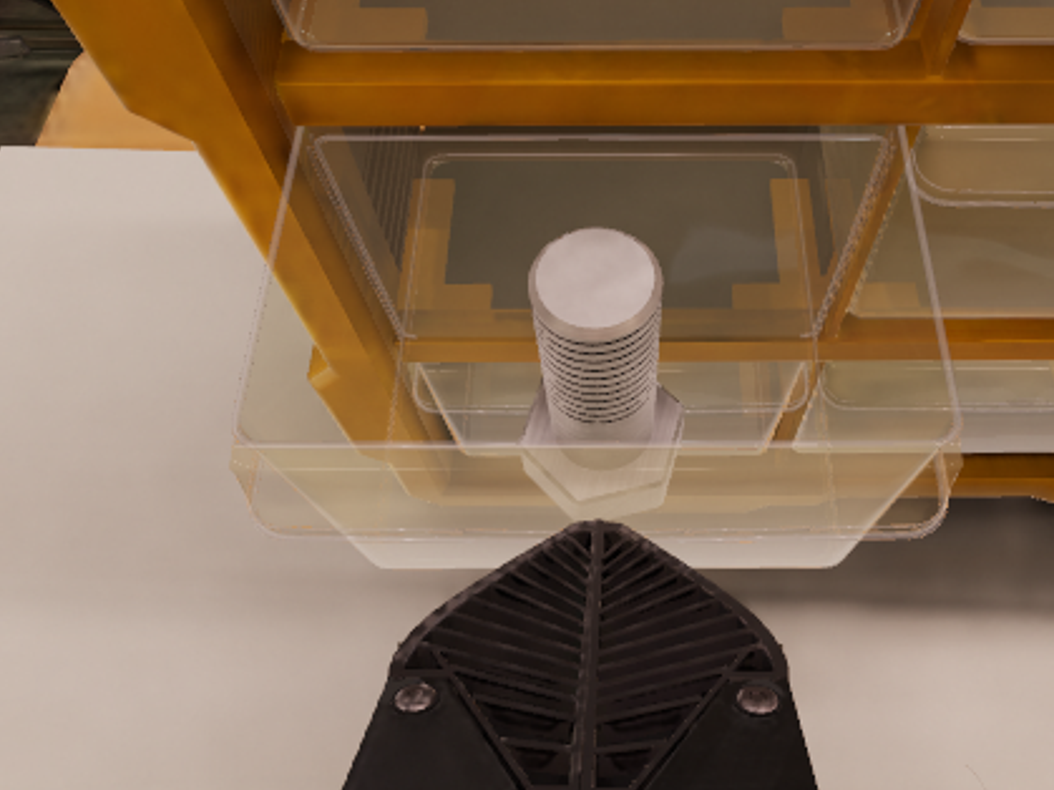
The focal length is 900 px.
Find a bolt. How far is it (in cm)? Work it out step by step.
Location: (597, 278)
Edge pixels: (536, 333), (658, 333)
Size in pixels = 658 − 536 = 122 px
Actual size ≈ 2.2 cm
Distance = focal length × actual size / size in pixels = 900 × 2.2 / 122 = 16.2 cm
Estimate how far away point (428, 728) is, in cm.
9.7
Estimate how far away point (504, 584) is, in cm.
12.9
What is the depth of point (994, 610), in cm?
33.3
